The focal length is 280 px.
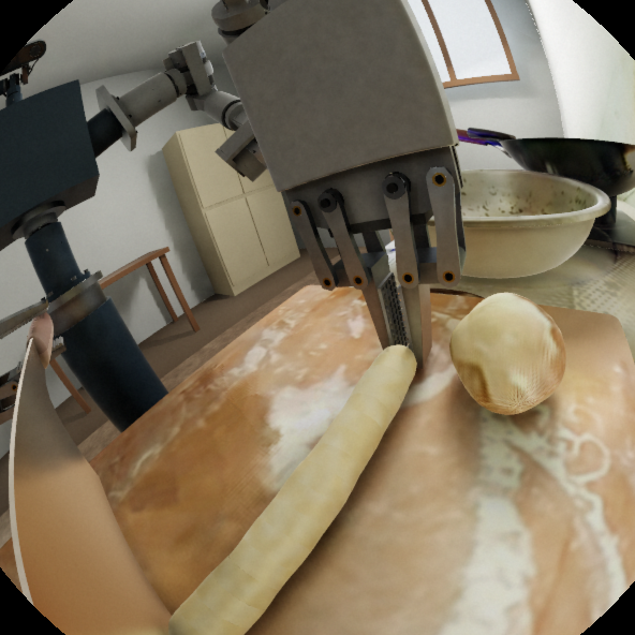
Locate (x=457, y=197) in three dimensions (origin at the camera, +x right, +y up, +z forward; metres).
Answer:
(0.069, 0.060, 0.118)

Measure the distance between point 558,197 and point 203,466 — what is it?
0.55 m

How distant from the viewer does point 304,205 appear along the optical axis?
0.14 metres

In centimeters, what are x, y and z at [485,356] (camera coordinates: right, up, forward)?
(7.8, -1.8, 11.3)

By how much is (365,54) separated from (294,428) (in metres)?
0.18

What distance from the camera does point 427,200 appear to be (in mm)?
107

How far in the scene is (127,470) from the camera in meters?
0.14

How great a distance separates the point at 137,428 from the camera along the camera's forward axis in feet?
0.59

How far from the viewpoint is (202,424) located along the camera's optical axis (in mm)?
170

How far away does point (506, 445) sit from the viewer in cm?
10.0

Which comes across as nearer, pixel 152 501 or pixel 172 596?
pixel 172 596

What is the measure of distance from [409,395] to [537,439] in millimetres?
76

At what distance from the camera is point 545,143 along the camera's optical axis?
0.860 ft

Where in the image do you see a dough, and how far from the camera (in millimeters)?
(359, 423), 115 millimeters

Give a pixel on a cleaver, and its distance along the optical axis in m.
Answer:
(28, 424), 0.059 m

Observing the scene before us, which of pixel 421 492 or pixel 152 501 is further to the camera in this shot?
pixel 152 501

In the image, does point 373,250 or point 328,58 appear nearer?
point 328,58

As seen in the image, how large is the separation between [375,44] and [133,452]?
27.0cm

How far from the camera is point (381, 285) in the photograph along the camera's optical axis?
0.15 meters
